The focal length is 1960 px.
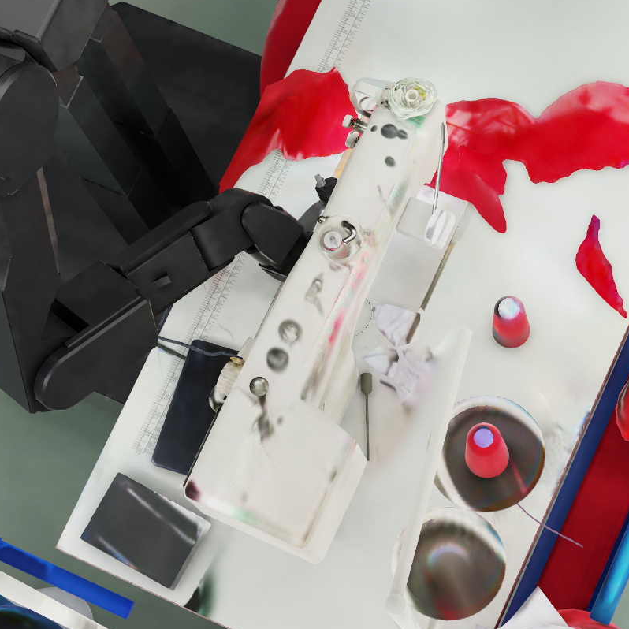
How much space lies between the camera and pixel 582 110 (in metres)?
2.506

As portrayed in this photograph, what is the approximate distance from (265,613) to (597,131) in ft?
2.425

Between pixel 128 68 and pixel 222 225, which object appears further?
pixel 128 68

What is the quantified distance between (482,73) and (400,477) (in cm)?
53.9

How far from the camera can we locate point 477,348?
2445 mm

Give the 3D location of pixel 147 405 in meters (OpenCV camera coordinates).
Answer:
(-0.210, 0.115, 2.477)

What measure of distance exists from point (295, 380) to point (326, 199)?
0.953 feet

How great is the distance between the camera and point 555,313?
244.4cm

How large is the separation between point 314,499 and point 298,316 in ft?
0.699

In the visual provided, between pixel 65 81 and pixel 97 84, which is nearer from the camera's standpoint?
pixel 65 81

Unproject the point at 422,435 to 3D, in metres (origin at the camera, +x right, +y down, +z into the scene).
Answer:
(0.133, 0.150, 2.425)

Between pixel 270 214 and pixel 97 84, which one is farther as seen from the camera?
pixel 97 84

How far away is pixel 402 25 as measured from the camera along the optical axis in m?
2.568

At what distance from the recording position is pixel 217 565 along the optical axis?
95.07 inches

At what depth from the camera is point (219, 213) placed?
2.344 meters

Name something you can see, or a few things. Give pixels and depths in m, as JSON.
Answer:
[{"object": "white sewing machine", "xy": [290, 399], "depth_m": 2.240}, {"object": "white scrap", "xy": [388, 362], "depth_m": 2.452}, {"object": "flat dark grey box", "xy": [139, 526], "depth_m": 2.412}]

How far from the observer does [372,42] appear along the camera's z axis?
2567 millimetres

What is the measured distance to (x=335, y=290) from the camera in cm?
226.4
